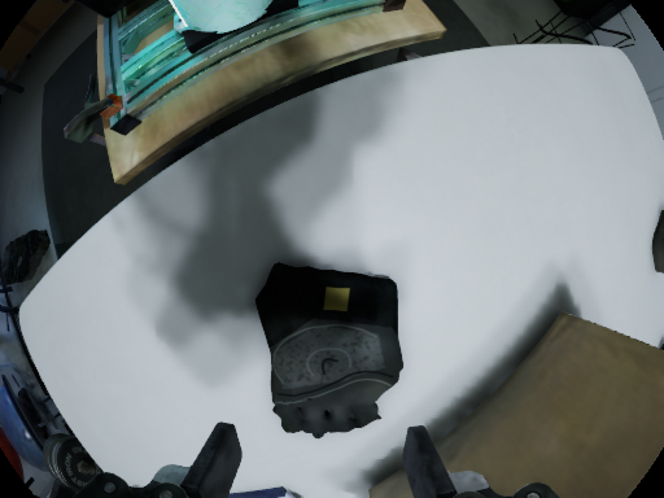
Depth estimate for the black glove at [320, 371], please.
19.0cm
Along the viewing direction, how far away is pixel [297, 477]?
21.3cm
Estimate how far from the lens pixel [320, 410] is.
19.4cm
In this picture, how far from the camera is pixel [564, 296]?
20.1cm
